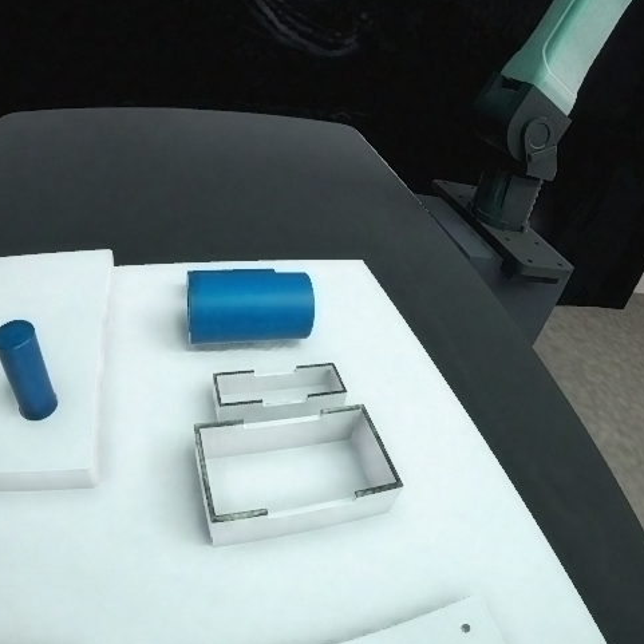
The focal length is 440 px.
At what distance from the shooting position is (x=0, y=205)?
1.003 ft

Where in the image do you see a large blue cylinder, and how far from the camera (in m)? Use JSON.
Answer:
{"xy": [228, 313], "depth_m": 0.194}

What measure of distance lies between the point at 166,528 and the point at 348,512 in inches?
2.52

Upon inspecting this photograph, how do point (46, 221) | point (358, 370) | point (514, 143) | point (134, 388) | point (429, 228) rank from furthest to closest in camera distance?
1. point (429, 228)
2. point (514, 143)
3. point (46, 221)
4. point (358, 370)
5. point (134, 388)

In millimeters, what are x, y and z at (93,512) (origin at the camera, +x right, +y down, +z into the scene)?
(-82, 67, 132)

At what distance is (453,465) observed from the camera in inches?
7.03

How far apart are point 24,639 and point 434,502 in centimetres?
15.8

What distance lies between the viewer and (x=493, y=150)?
0.403 metres

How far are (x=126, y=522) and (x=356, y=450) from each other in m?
0.095

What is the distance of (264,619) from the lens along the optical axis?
0.116 metres

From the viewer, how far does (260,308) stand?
0.652 ft

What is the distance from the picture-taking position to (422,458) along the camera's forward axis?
17.9 centimetres

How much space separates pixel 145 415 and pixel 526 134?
0.363m

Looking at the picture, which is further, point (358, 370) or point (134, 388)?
point (358, 370)

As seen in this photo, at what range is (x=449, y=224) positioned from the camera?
16.63 inches

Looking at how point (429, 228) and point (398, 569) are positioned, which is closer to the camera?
point (398, 569)

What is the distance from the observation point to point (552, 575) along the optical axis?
0.454 ft

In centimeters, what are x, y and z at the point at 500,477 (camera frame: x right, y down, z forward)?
(7.9, 6.9, 17.6)
